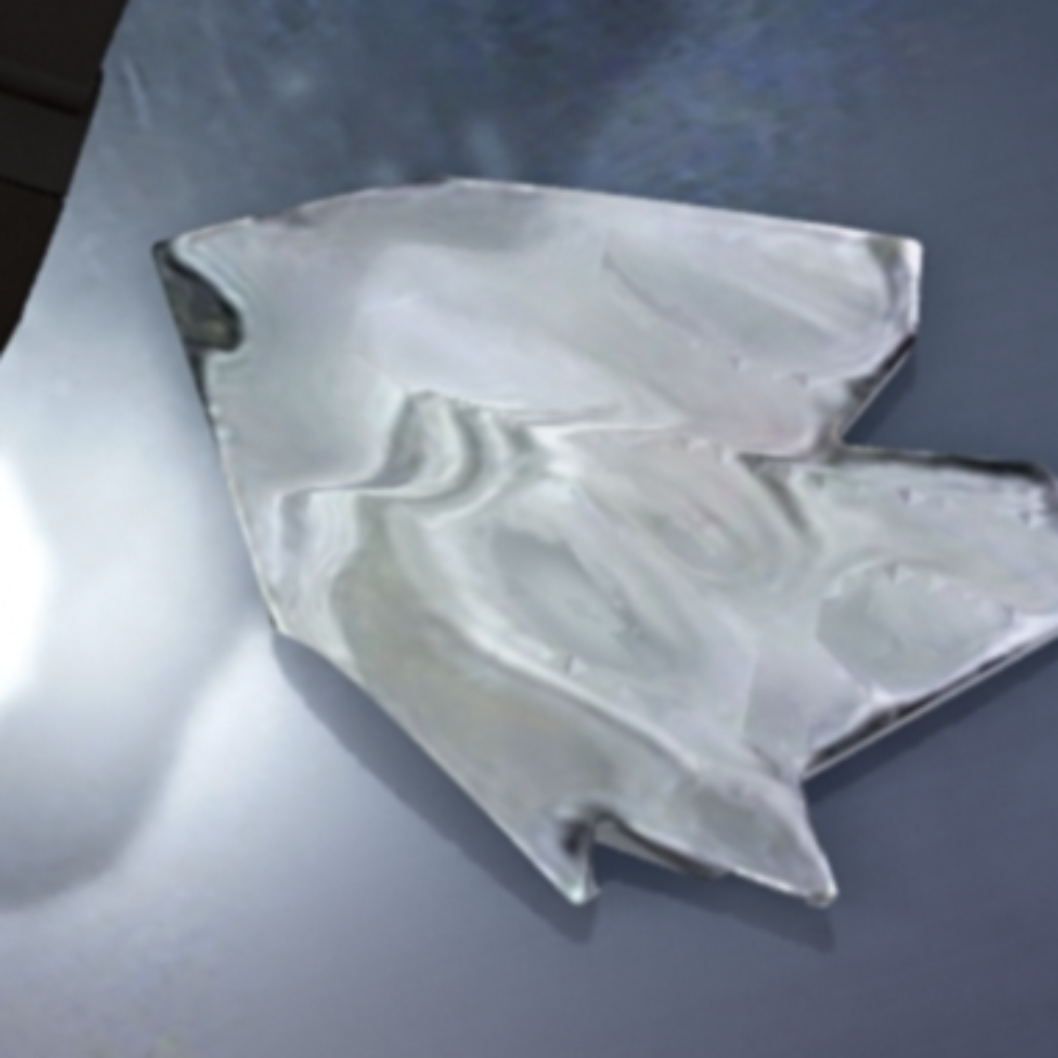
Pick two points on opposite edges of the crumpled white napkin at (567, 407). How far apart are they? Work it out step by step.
Physical size ~ 15.2 cm
Opposite edges: (349, 195), (896, 728)
Apparent size = sqrt((896 - 349)**2 + (728 - 195)**2) = 764 px
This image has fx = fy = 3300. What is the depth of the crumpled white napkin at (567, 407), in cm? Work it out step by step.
Depth = focal length * physical size / apparent size = 3300 * 15.2 / 764 = 65.7 cm
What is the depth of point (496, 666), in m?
0.614
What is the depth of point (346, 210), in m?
0.679
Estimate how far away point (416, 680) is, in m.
0.615
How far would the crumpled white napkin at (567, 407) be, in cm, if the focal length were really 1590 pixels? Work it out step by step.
Depth = focal length * physical size / apparent size = 1590 * 15.2 / 764 = 31.6 cm
